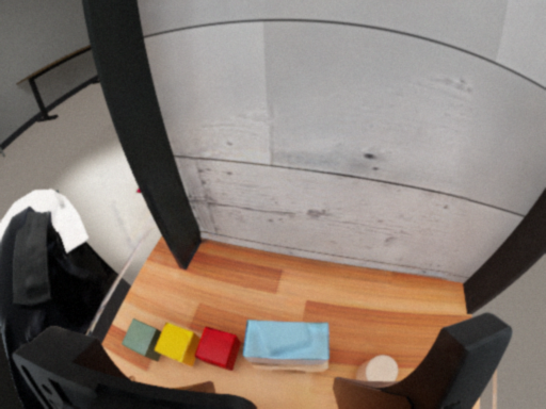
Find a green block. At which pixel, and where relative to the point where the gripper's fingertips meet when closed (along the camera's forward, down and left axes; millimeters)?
(146, 338), offset (55, 6, 113)

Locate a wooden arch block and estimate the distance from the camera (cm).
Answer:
(321, 366), 16.5 cm

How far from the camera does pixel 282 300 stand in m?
0.24

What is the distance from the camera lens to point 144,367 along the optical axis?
0.18m

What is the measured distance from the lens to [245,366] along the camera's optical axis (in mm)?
191

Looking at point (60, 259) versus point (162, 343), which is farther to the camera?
point (60, 259)

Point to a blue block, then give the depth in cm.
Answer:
(312,348), 15.2 cm

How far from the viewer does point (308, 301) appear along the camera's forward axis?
0.24 m

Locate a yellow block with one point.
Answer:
[180, 345]

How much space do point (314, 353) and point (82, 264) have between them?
1.330 ft

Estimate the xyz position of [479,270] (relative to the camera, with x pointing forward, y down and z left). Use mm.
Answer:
(202, 72, -226)

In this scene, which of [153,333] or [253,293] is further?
[253,293]

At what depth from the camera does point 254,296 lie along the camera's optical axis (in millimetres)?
242

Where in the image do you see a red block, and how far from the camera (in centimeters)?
(217,346), 17.9 centimeters

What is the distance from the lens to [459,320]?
0.20m

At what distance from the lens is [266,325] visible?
165 millimetres

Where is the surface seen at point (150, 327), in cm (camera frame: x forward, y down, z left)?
(18.8, 11.1, 11.0)

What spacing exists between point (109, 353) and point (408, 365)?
0.30 m

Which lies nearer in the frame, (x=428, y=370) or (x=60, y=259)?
(x=428, y=370)

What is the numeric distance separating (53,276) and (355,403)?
41.8 cm

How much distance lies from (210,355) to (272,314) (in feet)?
0.25

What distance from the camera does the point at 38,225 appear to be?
334 mm
